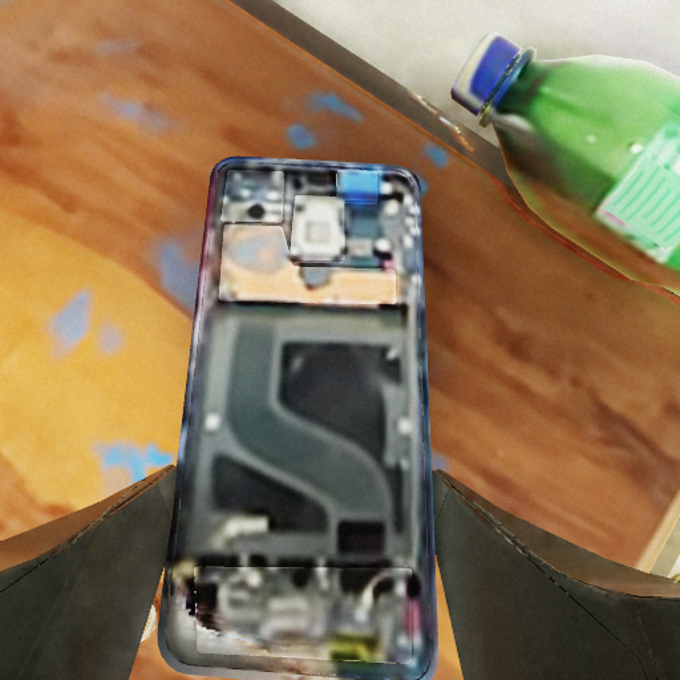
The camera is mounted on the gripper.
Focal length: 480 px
Question: From this vantage point, how far off is the open phone at pixel (336, 488) in centimeters?
Answer: 13.9 cm

Question: Can you tell me which is farther away, the spot at pixel (634, 76) or the spot at pixel (23, 571)?
Answer: the spot at pixel (634, 76)

Question: Which is nearer in depth, the spot at pixel (468, 668) or the spot at pixel (538, 570)?
Answer: the spot at pixel (538, 570)

